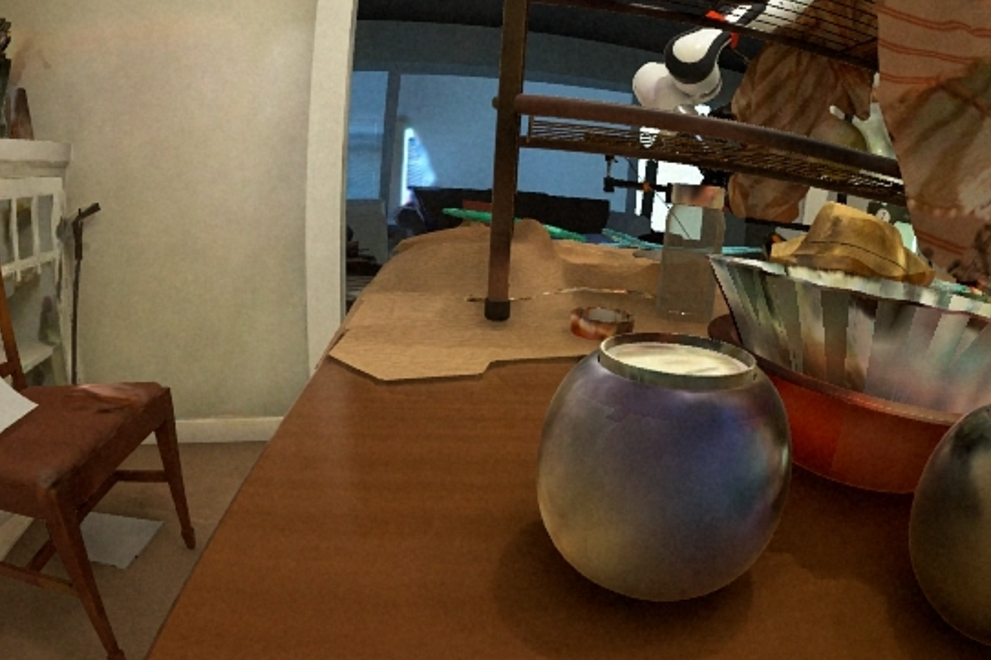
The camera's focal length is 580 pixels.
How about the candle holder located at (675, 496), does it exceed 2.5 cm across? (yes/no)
Yes.
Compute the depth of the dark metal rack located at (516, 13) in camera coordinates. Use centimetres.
Approximately 31.2 cm.
